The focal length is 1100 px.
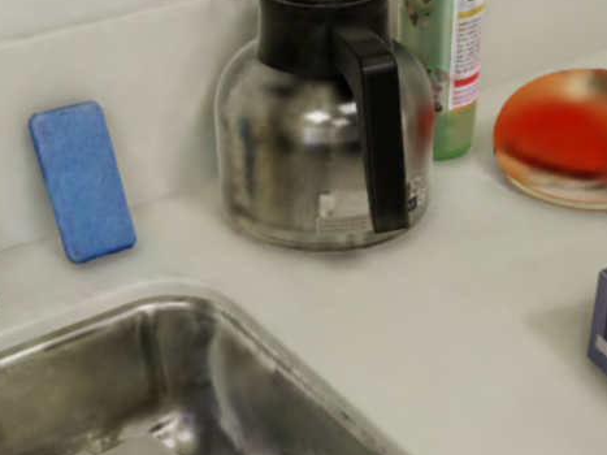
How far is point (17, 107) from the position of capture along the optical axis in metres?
0.779

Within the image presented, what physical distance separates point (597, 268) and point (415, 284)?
13.3 cm

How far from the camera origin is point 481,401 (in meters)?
0.656

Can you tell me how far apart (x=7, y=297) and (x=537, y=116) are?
44.2 centimetres

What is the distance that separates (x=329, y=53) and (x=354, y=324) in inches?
7.22

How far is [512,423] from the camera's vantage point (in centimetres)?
63.8

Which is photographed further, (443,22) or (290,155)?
(443,22)

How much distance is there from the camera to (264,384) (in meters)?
0.742

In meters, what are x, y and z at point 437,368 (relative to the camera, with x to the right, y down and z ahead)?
(0.084, 0.088, 0.684)

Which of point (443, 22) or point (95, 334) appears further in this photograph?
point (443, 22)

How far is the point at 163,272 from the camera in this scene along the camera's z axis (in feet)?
2.580

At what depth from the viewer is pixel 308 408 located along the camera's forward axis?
27.46 inches

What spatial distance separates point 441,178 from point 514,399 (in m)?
0.280

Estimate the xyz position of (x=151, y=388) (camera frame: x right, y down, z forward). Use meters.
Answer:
(-0.111, 0.118, 0.810)

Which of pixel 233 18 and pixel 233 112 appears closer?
pixel 233 112

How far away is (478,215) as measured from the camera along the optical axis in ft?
2.772

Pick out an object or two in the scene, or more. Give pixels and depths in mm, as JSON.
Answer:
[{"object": "blue sponge", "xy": [64, 142], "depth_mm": 775}, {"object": "steel coffee carafe", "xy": [330, 178], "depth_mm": 765}, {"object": "red paddle", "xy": [579, 144], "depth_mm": 875}]

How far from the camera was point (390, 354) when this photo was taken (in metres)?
0.698
